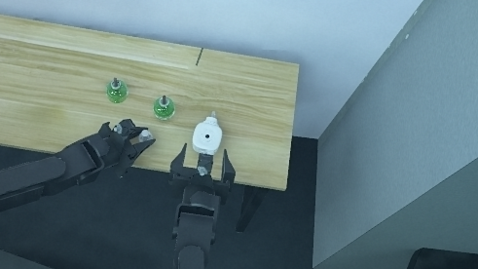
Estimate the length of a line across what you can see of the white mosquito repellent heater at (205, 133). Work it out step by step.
Actual size: about 6.0 cm
Opposite edges: (193, 133), (221, 133)
Size in pixels = 221 - 193 = 28 px
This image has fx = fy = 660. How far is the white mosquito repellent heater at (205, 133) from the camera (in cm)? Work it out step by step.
Depth = focal length * actual size / size in pixels = 660 * 6.0 / 28 = 141.4 cm
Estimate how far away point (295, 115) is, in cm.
200.7
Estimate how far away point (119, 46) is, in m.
1.514
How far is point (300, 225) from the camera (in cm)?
208.4
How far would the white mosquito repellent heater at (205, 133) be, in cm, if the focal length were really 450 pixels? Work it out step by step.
Depth = focal length * actual size / size in pixels = 450 * 6.0 / 28 = 96.4 cm
